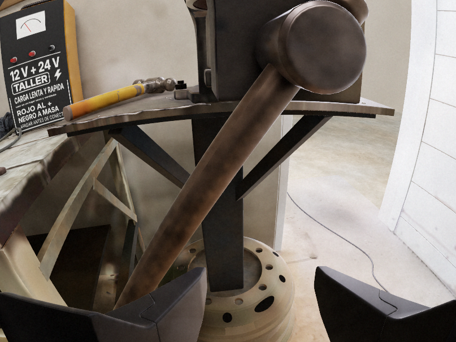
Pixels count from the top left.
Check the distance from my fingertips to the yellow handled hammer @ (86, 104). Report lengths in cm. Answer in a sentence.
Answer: That's about 34.6 centimeters.
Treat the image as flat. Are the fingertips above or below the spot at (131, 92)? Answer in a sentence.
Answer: The fingertips appear below the spot at (131, 92) in the image.
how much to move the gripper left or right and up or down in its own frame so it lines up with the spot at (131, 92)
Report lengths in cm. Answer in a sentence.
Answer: Move the gripper 19.0 centimeters left and 15.2 centimeters up.
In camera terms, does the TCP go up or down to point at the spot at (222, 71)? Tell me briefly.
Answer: Should be up.
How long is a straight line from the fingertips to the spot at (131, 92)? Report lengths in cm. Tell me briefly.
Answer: 39.2 centimeters away.
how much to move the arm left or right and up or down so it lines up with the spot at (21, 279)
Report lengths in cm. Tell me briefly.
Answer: Roughly 30.3 centimeters left and 9.6 centimeters down.
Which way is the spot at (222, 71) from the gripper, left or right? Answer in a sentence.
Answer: The answer is left.
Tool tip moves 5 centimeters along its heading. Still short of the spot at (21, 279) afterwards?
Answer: Yes.
